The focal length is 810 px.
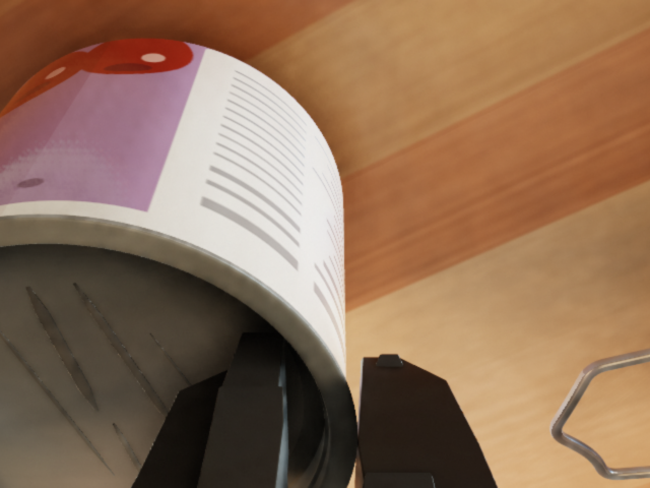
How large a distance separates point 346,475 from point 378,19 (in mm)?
78

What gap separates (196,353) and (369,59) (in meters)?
0.069

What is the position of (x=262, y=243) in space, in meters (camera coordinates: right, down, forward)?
(-0.007, 0.000, 0.094)

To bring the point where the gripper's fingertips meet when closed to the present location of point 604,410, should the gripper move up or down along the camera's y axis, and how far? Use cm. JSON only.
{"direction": "down", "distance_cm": 1.9}

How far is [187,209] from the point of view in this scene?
0.090m

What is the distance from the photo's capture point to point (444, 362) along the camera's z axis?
0.611 feet

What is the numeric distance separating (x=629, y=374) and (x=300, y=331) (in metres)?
0.125

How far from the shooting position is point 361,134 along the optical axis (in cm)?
15.3

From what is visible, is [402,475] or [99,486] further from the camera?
[99,486]

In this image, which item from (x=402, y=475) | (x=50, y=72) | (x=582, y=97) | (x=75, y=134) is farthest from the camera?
(x=582, y=97)

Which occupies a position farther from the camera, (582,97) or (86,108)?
(582,97)

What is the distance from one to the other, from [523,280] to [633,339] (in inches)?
1.25

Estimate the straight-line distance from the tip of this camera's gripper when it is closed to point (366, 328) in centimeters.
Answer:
7.8

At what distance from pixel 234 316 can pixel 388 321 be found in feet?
0.286

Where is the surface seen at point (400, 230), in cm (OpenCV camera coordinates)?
(1.5, -0.3, 16.5)

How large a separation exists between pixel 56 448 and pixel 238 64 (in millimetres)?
62

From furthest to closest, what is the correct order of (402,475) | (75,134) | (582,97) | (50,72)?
(582,97) → (50,72) → (75,134) → (402,475)

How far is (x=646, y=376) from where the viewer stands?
0.188m

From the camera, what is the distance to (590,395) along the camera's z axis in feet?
0.630

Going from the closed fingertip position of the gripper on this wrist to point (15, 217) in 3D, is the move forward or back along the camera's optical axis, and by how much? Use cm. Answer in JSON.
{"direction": "back", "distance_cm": 2.2}

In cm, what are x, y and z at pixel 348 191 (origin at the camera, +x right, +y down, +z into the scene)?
(0.5, -1.0, 16.0)

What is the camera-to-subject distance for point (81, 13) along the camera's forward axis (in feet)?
0.460

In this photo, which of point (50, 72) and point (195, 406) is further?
point (50, 72)

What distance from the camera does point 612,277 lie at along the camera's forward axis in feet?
0.564

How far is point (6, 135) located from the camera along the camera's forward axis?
10.5 centimetres

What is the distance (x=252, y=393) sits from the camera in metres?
0.088

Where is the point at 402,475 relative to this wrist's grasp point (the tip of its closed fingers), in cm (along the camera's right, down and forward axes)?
(0.8, 0.2, -2.5)
